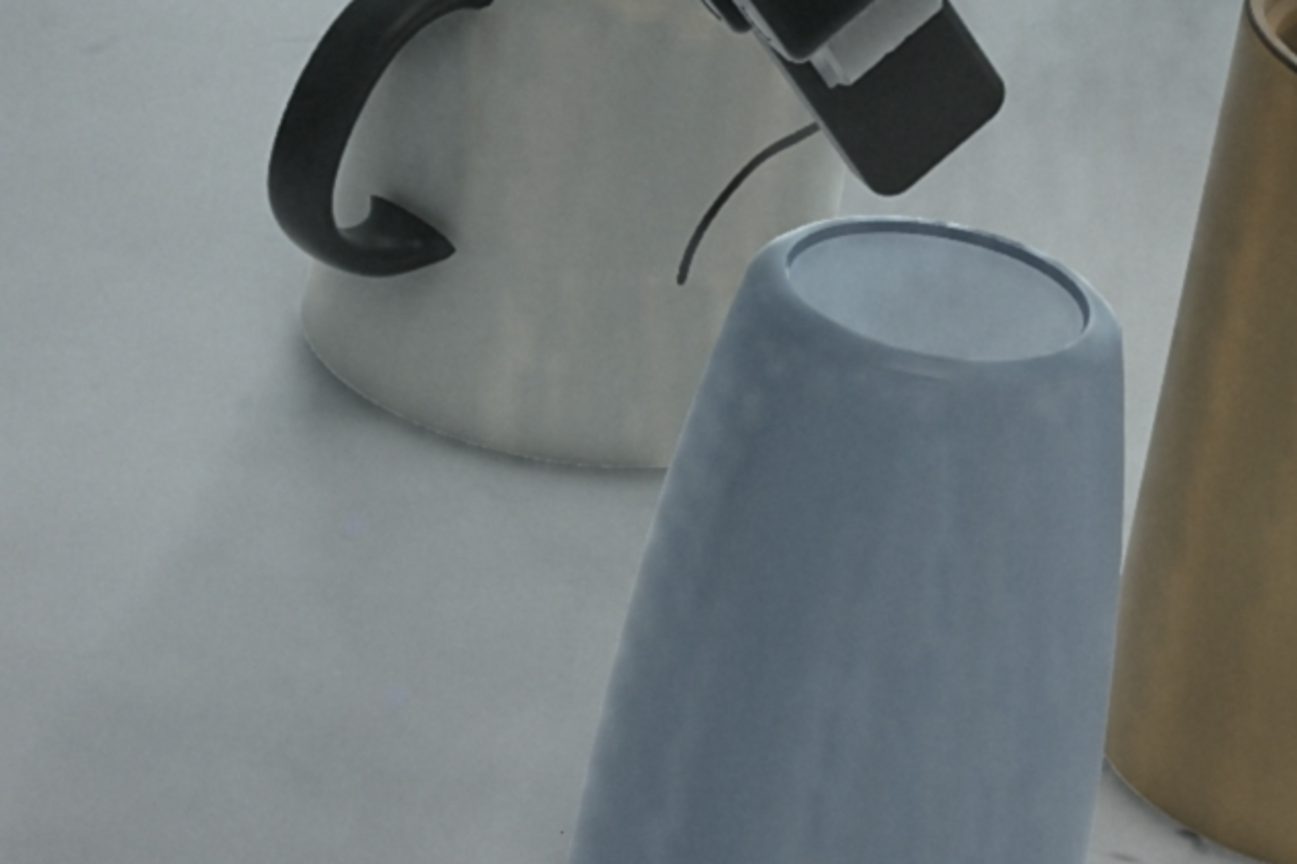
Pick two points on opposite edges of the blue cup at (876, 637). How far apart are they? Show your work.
Real span ≈ 7.1 cm
Edge pixels: (632, 589), (1111, 685)
Apparent span = √((1111 - 632)² + (685 - 589)²) = 489 px
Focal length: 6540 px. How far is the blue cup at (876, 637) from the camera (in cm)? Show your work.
Distance from the camera = focal length · real span / apparent span = 6540 · 7.1 / 489 = 95.0 cm
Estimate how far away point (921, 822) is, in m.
0.94
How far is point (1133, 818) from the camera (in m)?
1.04
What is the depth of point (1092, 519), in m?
0.94
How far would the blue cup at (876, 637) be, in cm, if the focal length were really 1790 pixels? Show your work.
Distance from the camera = focal length · real span / apparent span = 1790 · 7.1 / 489 = 26.0 cm
